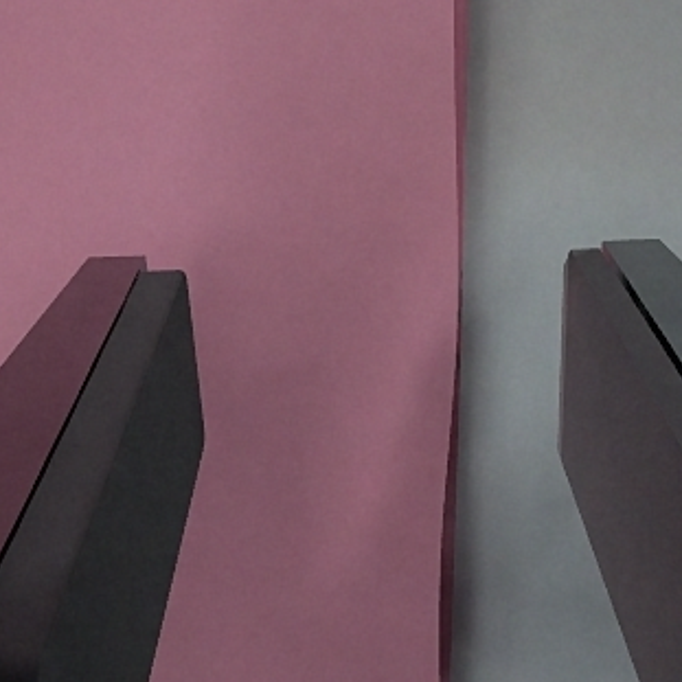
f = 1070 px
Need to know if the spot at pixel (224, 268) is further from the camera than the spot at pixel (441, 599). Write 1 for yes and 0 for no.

0

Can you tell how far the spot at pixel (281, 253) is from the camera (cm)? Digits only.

12.8

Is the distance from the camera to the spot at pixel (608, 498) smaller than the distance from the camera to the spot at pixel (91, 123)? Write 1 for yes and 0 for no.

1

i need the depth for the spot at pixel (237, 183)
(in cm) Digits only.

12.3

